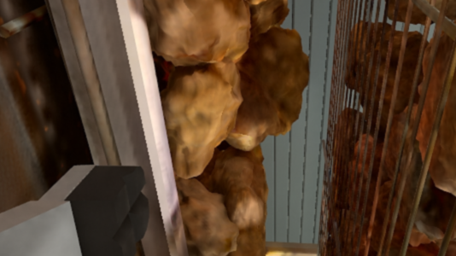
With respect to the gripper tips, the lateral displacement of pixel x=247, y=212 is 1.9 cm left.
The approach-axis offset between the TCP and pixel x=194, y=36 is 3.8 cm.
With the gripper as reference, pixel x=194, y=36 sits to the left.
